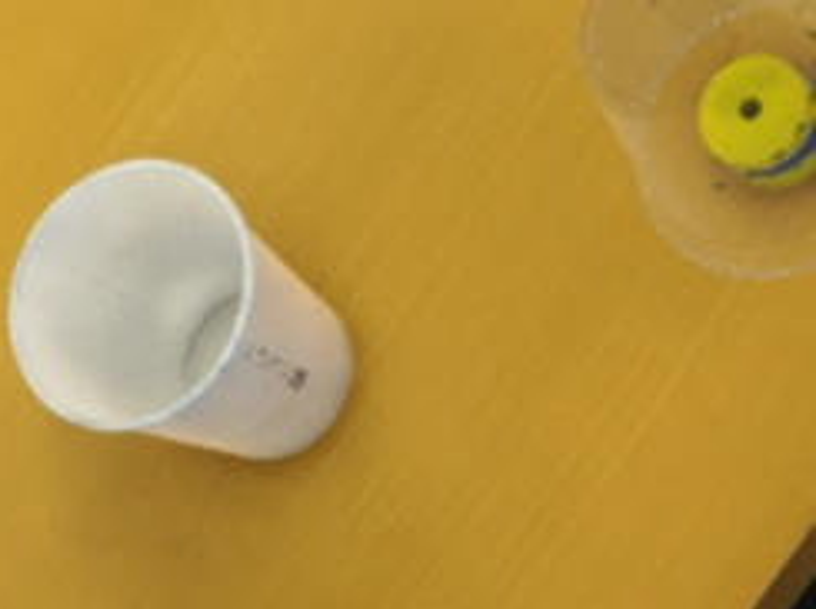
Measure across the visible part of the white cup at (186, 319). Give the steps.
True span ≈ 8.6 cm
Endpoints: (74, 422), (267, 246)
Apparent span = √((267 - 74)² + (422 - 246)²) = 261 px
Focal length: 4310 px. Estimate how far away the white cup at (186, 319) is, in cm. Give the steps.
Distance from the camera = focal length · true span / apparent span = 4310 · 8.6 / 261 = 142.0 cm
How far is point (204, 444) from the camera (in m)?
1.442
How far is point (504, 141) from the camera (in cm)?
146.0
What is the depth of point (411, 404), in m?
1.458
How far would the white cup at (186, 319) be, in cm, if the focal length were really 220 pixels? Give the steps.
Distance from the camera = focal length · true span / apparent span = 220 · 8.6 / 261 = 7.2 cm
